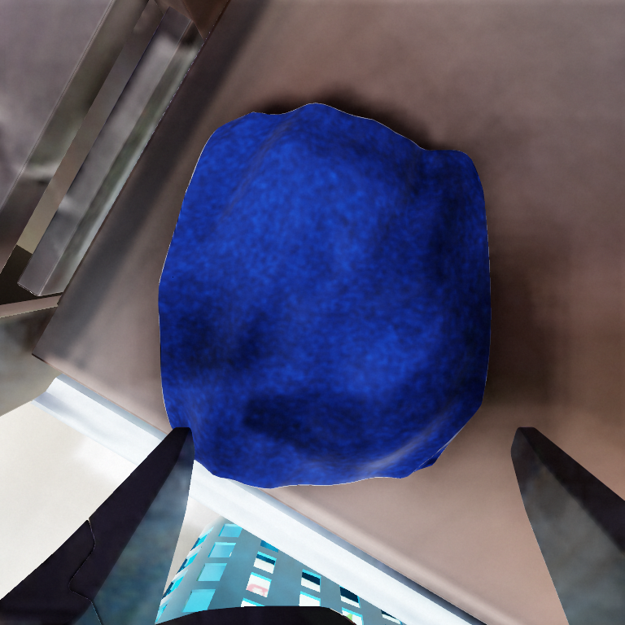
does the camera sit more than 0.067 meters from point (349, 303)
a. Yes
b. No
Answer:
a.
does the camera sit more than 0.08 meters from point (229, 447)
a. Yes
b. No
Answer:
a.
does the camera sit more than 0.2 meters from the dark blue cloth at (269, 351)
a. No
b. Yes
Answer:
a.
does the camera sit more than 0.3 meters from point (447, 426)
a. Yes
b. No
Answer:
b.
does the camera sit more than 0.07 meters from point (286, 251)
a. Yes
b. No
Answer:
a.
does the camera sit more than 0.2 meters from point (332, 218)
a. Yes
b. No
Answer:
b.
